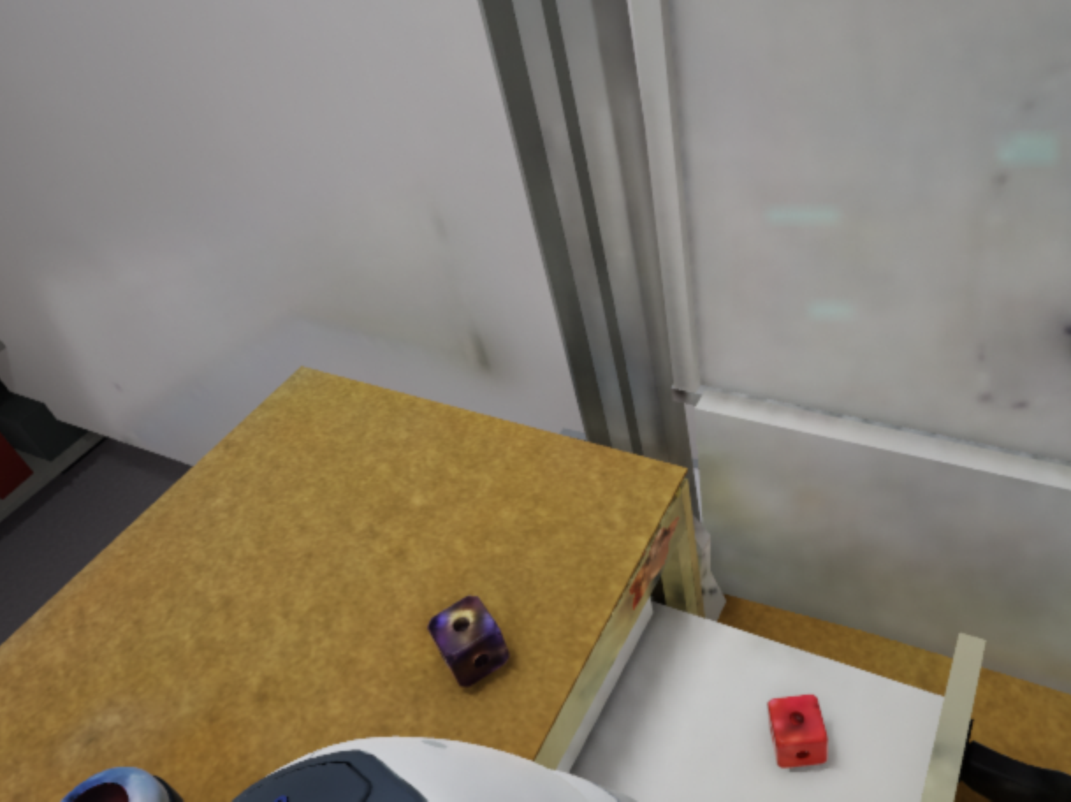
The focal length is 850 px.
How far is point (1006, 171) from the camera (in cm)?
45.3
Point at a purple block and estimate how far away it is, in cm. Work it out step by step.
Pixel: (466, 656)
Edge pixels: (449, 607), (489, 673)
Span in the image = sqrt((489 - 449)^2 + (673 - 607)^2) = 77 px
Actual span: about 4.7 cm
Distance = focal length * actual span / span in the image = 850 * 4.7 / 77 = 51.9 cm
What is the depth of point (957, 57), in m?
0.429
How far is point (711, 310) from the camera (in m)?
0.608
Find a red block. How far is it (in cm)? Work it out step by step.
Pixel: (801, 711)
Edge pixels: (793, 696), (802, 766)
Span in the image = sqrt((802 - 793)^2 + (766 - 696)^2) = 71 px
Actual span: about 4.4 cm
Distance = focal length * actual span / span in the image = 850 * 4.4 / 71 = 52.7 cm
